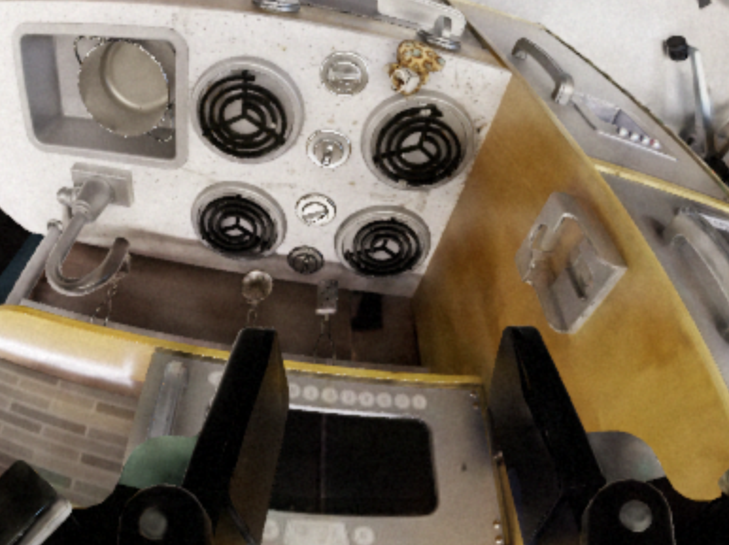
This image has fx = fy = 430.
In this image, the depth of the spot at pixel x=259, y=132 is roughly 45.4 centimeters.
Measured from the camera, the spot at pixel x=229, y=247 is 59.1 centimeters away.
The distance from the camera to the spot at pixel x=626, y=340 is 23.2 centimeters.
From where the picture was taken, the spot at pixel x=703, y=200 is about 32.6 centimeters away.
Seen from the camera, the spot at pixel x=114, y=206 lies at a depth of 54.7 centimeters.
